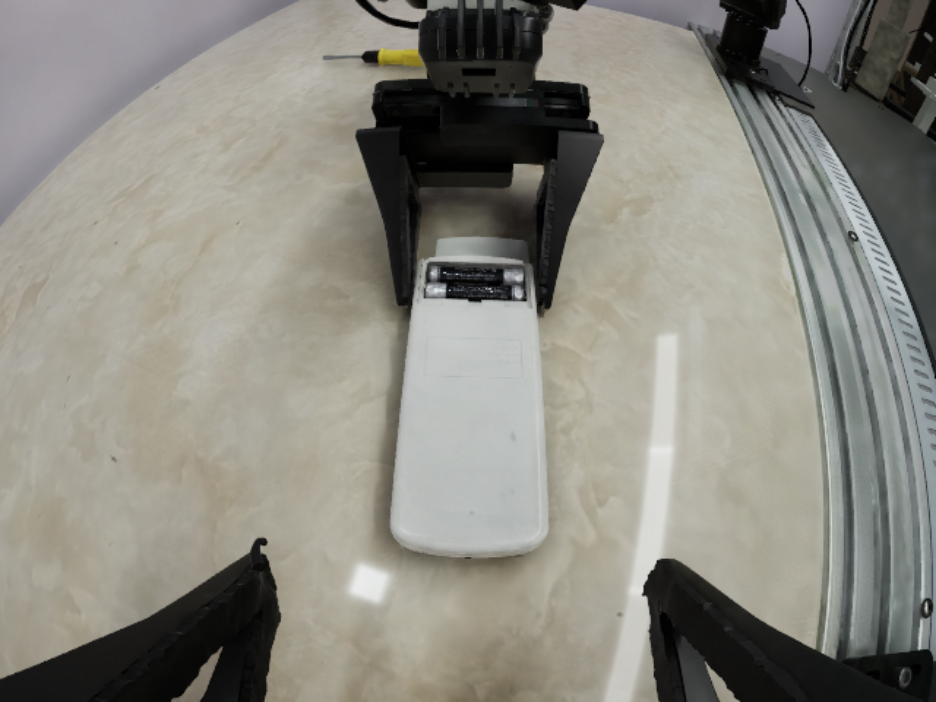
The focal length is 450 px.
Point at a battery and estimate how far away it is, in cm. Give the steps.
Location: (474, 290)
Edges: (424, 291), (523, 294)
Size in the image = √((523 - 424)² + (294 - 291)²) = 99 px
True size ≈ 4.3 cm
Distance = focal length × true size / size in the image = 450 × 4.3 / 99 = 19.5 cm
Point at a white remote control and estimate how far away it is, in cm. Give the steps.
Location: (474, 419)
Edges: (400, 407), (543, 407)
Size in the image = 543 - 400 = 143 px
True size ≈ 5.2 cm
Distance = focal length × true size / size in the image = 450 × 5.2 / 143 = 16.4 cm
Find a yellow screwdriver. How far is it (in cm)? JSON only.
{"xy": [402, 57], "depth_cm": 36.8}
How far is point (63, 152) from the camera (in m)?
0.363
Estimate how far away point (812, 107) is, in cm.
41.0
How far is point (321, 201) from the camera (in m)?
0.257
